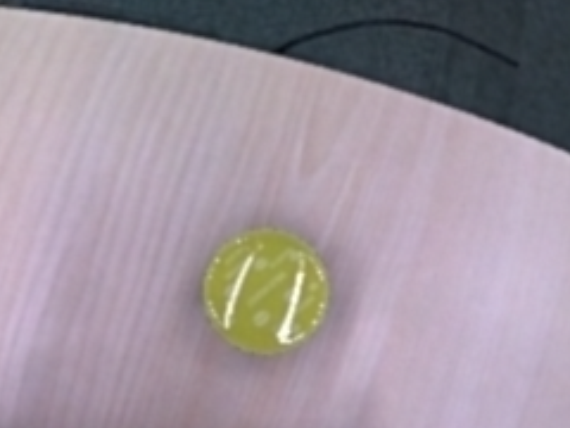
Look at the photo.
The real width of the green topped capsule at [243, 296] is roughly 54 mm.
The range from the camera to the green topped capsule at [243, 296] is 223 mm.
